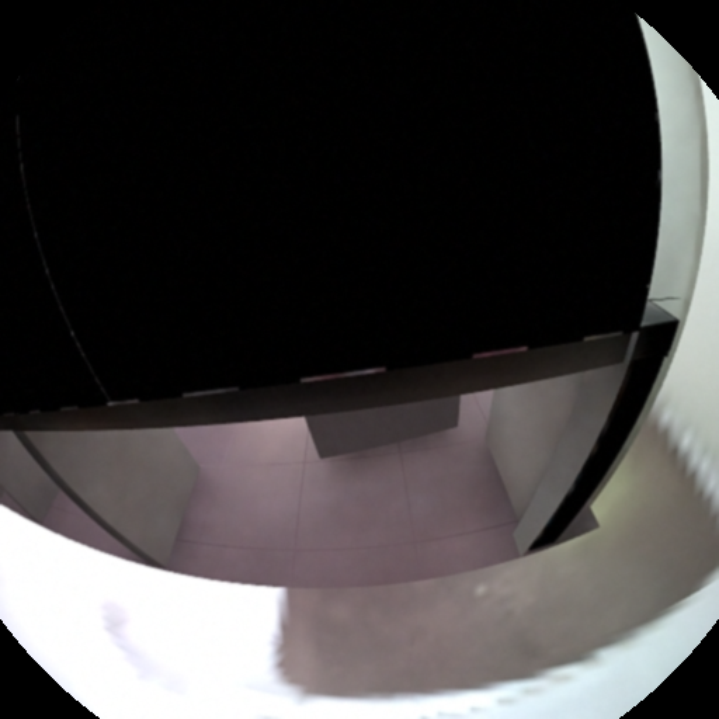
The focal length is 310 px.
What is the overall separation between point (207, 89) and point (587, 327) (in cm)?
47.0

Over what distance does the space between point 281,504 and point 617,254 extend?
1.21 metres

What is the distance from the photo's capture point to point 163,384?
1.054ft

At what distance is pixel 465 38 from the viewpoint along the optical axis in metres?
0.14

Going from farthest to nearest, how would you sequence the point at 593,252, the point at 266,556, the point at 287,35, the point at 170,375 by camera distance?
the point at 266,556, the point at 170,375, the point at 593,252, the point at 287,35

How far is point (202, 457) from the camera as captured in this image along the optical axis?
4.273ft

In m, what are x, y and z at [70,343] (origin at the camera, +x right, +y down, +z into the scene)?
(-0.392, -0.022, 0.283)

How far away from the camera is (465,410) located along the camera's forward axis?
4.378 ft

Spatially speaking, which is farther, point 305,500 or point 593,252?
point 305,500

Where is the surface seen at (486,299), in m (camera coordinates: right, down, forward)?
(0.126, -0.059, 0.282)

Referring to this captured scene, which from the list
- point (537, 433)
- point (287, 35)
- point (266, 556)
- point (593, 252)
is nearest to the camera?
point (287, 35)

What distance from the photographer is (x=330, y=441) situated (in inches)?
43.62

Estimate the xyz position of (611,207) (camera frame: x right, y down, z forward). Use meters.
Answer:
(0.272, -0.164, 0.220)

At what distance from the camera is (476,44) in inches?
5.77

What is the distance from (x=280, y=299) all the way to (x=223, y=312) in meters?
0.06

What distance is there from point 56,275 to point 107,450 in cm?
75.7

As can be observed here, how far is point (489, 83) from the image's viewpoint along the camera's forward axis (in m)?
0.17

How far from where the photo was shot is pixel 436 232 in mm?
243

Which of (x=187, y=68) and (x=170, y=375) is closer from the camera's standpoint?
(x=187, y=68)

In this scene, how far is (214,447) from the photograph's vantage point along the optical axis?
135.4cm

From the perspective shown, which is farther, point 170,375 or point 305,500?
point 305,500

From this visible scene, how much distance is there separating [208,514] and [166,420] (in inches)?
35.89

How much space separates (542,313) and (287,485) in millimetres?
1119
